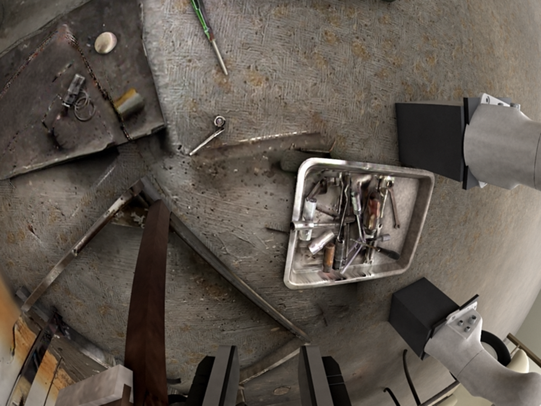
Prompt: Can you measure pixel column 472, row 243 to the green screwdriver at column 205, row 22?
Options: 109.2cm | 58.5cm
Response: 109.2cm

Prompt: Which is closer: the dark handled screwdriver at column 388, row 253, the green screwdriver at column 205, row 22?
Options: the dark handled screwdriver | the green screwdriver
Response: the green screwdriver

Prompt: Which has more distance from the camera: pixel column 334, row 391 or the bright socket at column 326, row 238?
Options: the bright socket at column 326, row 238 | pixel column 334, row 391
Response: the bright socket at column 326, row 238

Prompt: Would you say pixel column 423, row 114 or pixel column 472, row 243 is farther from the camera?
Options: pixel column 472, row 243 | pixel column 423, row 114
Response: pixel column 472, row 243

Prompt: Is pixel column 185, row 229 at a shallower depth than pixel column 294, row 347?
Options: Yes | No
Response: Yes

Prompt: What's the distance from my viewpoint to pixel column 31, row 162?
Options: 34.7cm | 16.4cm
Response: 34.7cm

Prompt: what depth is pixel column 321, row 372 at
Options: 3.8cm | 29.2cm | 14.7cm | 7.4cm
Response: 7.4cm

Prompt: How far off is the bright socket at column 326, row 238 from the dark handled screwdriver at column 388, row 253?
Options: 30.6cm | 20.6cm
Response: 20.6cm

